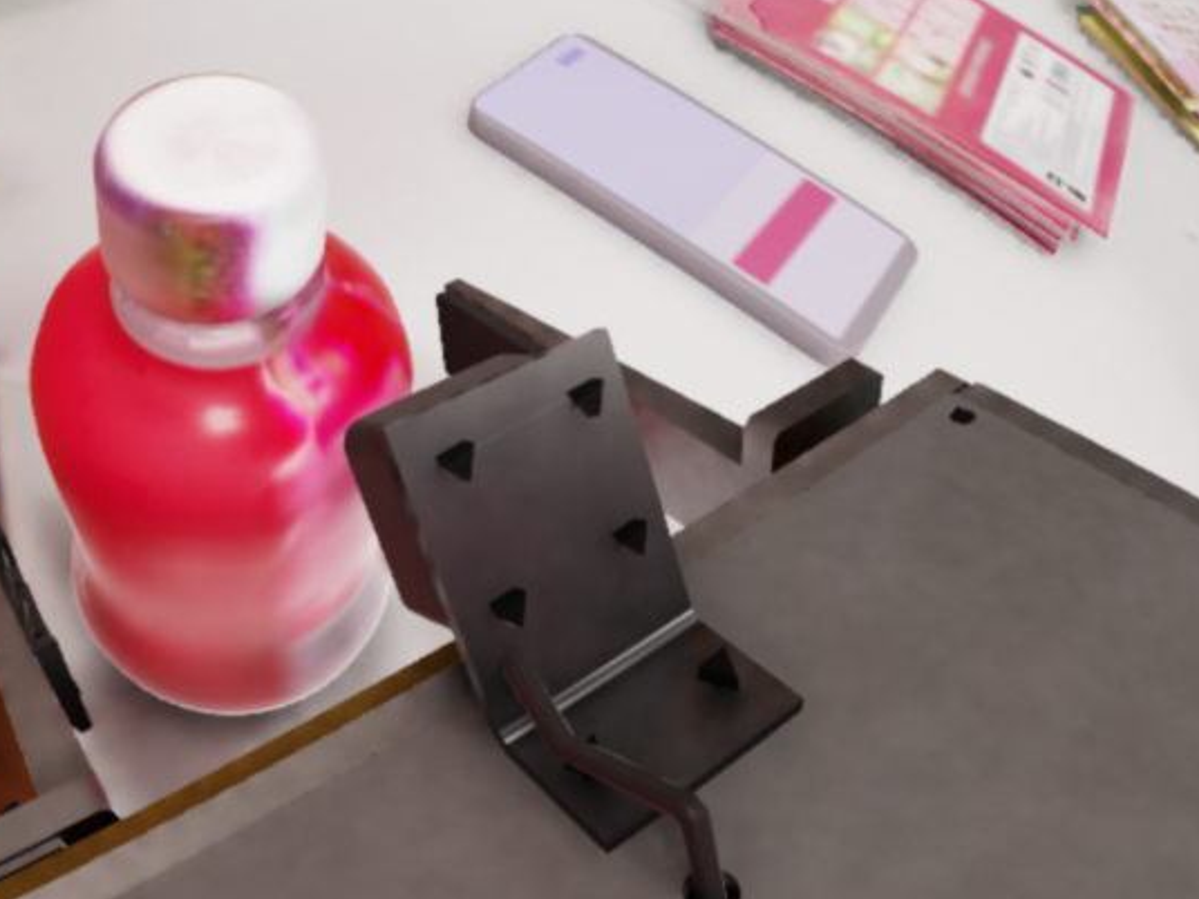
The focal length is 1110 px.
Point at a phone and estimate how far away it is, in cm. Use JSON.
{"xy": [681, 211], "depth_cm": 35.7}
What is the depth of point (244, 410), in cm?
17.2
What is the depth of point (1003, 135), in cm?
41.5
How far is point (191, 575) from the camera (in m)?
0.190
